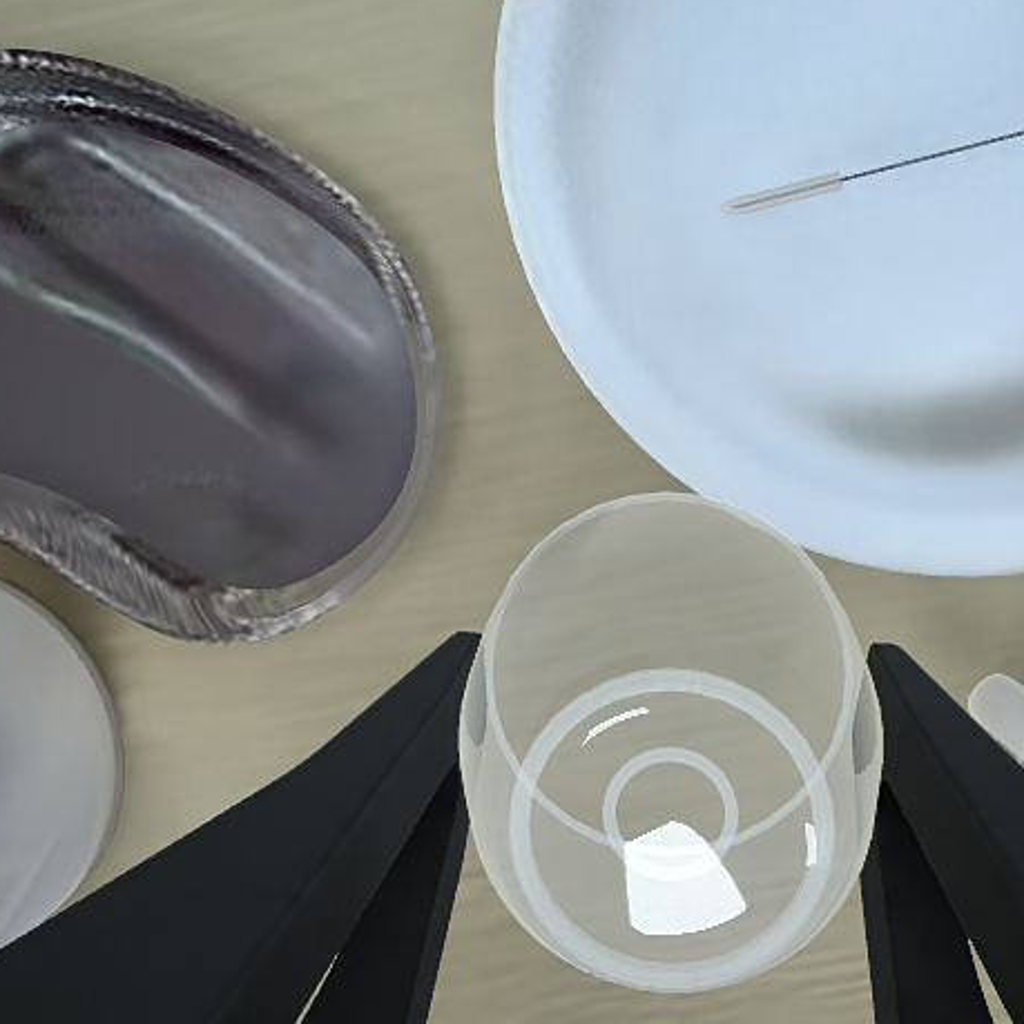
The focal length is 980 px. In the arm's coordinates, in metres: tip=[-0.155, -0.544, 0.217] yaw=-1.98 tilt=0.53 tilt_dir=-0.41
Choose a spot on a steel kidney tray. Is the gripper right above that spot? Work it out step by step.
Steel kidney tray: pixel (172, 440)
Spot straight below the gripper: (671, 540)
Gap right in the image ≈ -0.141 m
Gap up in the image ≈ 0.018 m
Image right, in the arm's axes = (cos(yaw), sin(yaw)) = (cos(-1.98), sin(-1.98)) = (-0.398, -0.917)
Image up, in the arm's axes = (-sin(yaw), cos(yaw)) = (0.917, -0.398)
Move = gap right × image right + gap up × image up = -0.141 × (-0.398, -0.917) + 0.018 × (0.917, -0.398) = (0.073, 0.122) m
Goal = tip + move = (-0.155, -0.544) + (0.073, 0.122) = (-0.082, -0.422) m
Length of the move = √(0.073² + 0.122²) = 0.142 m
Lined up (within 0.02 m)? 0.142 ≥ 0.02, so no
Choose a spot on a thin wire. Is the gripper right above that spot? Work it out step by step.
Thin wire: pixel (750, 204)
Spot straight below the gripper: (671, 540)
Gap right in the image ≈ 0.014 m
Gap up in the image ≈ 0.090 m
Image right, in the arm's axes = (cos(yaw), sin(yaw)) = (cos(-1.98), sin(-1.98)) = (-0.398, -0.917)
Image up, in the arm's axes = (-sin(yaw), cos(yaw)) = (0.917, -0.398)
Move = gap right × image right + gap up × image up = 0.014 × (-0.398, -0.917) + 0.090 × (0.917, -0.398) = (0.077, -0.049) m
Goal = tip + move = (-0.155, -0.544) + (0.077, -0.049) = (-0.078, -0.593) m
Length of the move = √(0.077² + (-0.049)²) = 0.091 m
Lined up (within 0.02 m)? 0.091 ≥ 0.02, so no
